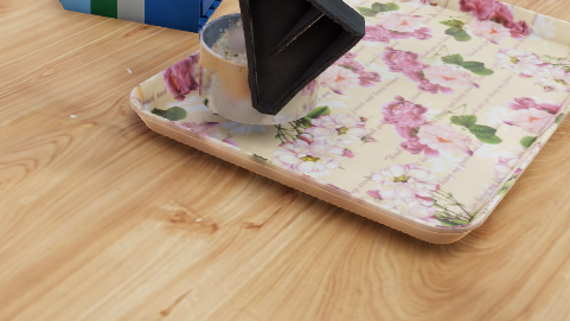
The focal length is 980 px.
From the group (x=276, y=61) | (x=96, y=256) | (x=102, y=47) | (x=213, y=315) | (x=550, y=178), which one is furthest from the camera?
(x=102, y=47)

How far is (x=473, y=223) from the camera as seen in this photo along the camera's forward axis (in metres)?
0.475

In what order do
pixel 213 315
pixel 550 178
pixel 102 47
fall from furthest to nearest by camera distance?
pixel 102 47 → pixel 550 178 → pixel 213 315

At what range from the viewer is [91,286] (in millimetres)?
441

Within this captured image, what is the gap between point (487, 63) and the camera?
26.01 inches

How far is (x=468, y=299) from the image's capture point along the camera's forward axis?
0.454 meters

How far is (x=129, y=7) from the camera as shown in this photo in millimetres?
669

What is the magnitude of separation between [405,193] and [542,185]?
0.277ft

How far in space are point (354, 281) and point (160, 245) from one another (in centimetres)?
9.4

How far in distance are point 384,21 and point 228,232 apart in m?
0.279

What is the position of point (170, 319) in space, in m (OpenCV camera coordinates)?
(-0.050, 0.069, 0.427)

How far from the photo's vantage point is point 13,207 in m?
0.485

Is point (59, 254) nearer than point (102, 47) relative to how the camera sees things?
Yes

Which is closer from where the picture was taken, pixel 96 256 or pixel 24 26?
pixel 96 256

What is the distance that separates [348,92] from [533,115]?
0.383ft

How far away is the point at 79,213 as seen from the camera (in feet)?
1.593

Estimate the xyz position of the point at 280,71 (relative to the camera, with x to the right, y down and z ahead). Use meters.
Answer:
(-0.002, -0.047, 0.513)

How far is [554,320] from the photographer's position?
17.55 inches

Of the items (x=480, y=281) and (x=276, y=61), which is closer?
(x=480, y=281)

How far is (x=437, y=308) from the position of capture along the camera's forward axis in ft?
1.464

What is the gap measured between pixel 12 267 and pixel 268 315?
118mm

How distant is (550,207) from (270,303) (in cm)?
17.7

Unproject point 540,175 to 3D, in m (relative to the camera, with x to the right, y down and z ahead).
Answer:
(0.146, 0.009, 0.551)
